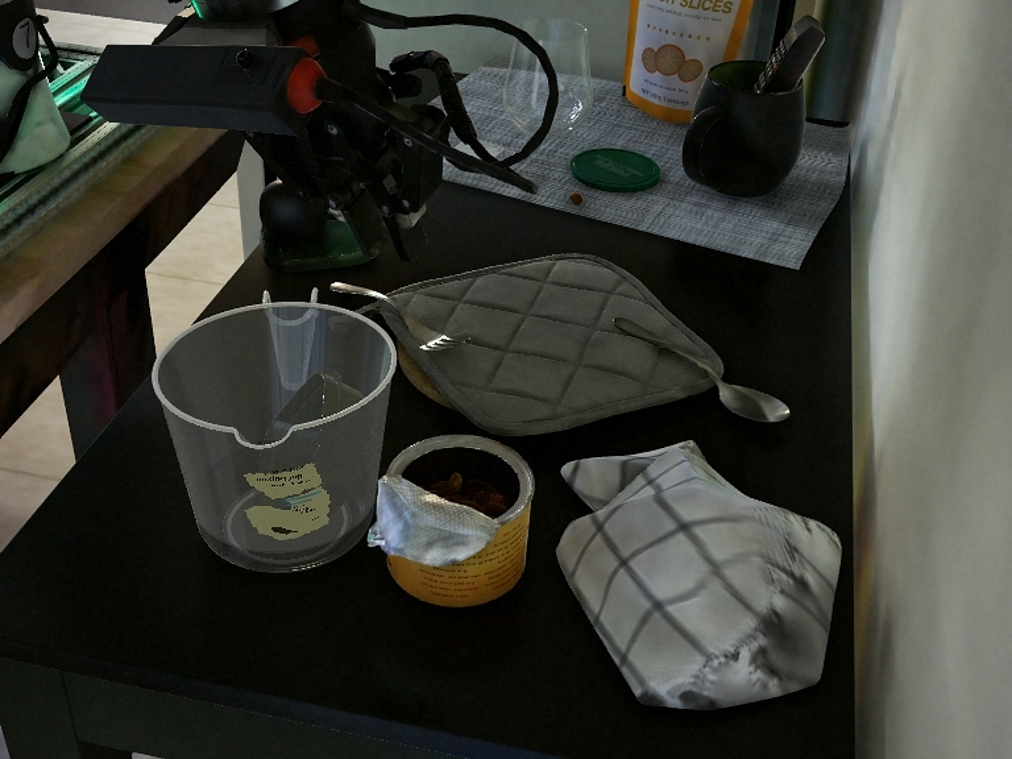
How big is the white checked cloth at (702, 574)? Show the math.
Real span ~ 16.4 cm
Opposite edges: (577, 596), (841, 550)
Apparent span = sqrt((841 - 577)**2 + (596 - 550)**2) = 268 px
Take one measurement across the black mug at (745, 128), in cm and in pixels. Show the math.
Real span ~ 10.6 cm
Opposite edges: (692, 112), (802, 145)
Apparent span = sqrt((802 - 692)**2 + (145 - 112)**2) = 115 px
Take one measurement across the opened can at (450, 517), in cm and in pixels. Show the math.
Real span ~ 10.5 cm
Opposite edges: (440, 608), (460, 434)
Apparent span = sqrt((460 - 440)**2 + (608 - 434)**2) = 175 px
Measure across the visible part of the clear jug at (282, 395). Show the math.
Real span ~ 16.1 cm
Opposite edges: (254, 305), (335, 559)
Apparent span = sqrt((335 - 254)**2 + (559 - 305)**2) = 267 px
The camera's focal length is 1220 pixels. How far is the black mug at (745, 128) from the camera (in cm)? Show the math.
Distance = focal length * real span / apparent span = 1220 * 10.6 / 115 = 112.5 cm
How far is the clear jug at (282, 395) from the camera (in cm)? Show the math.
Distance = focal length * real span / apparent span = 1220 * 16.1 / 267 = 73.6 cm
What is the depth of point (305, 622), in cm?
69.0
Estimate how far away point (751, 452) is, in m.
0.837
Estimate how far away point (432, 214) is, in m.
1.104
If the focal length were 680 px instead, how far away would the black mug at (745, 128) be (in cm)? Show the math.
Distance = focal length * real span / apparent span = 680 * 10.6 / 115 = 62.7 cm
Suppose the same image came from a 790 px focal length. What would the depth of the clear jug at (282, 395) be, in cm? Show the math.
Distance = focal length * real span / apparent span = 790 * 16.1 / 267 = 47.6 cm
